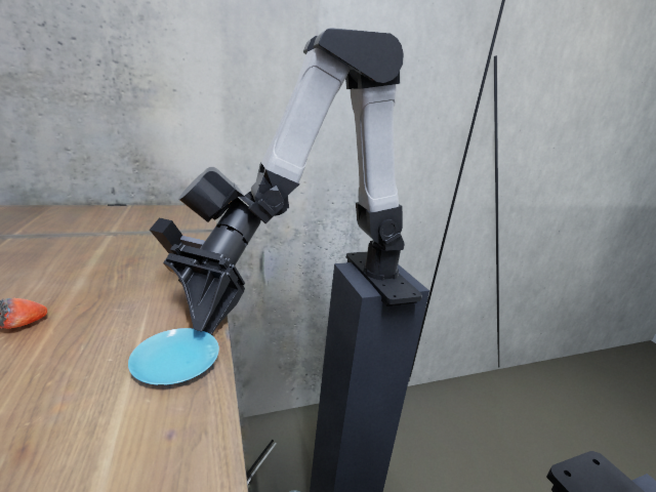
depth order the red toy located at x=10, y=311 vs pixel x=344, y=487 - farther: Pixel x=344, y=487.
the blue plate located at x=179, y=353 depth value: 0.422 m.
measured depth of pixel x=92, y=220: 0.809 m.
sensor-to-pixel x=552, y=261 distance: 1.582 m.
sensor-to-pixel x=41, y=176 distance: 0.860 m.
